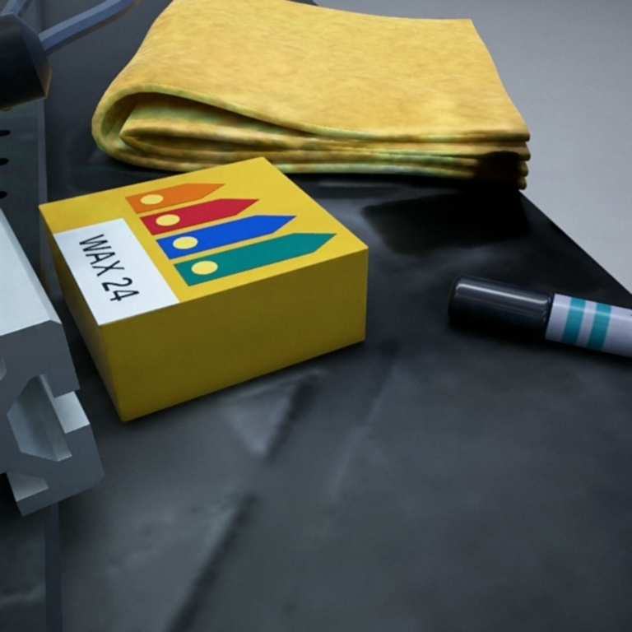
what is distance of the marker near (x=472, y=299) to the camera
Options: 0.191 meters | 0.100 meters
0.191 meters

How far back from the lens is the yellow cloth near (x=199, y=73)?
Options: 0.073 meters | 0.143 meters | 0.280 meters | 0.546 meters
0.280 meters

Which of these is closer to the viewer: the surface at (x=341, y=271) or the surface at (x=12, y=602)?
Options: the surface at (x=12, y=602) | the surface at (x=341, y=271)
the surface at (x=12, y=602)

Need depth of the crayon box near (x=165, y=250) from the camera.
Options: 0.353 meters | 0.175 meters
0.175 meters

0.2 meters: is the surface at (x=35, y=316) farther than that from the camera?
Options: No | Yes
No

From the crayon box near (x=165, y=250), how far is the marker near (x=472, y=299)?
Options: 0.079 meters | 0.150 meters
0.079 meters

Is the surface at (x=546, y=312) nearer the camera than the surface at (x=123, y=625) is?
Options: Yes | No
No

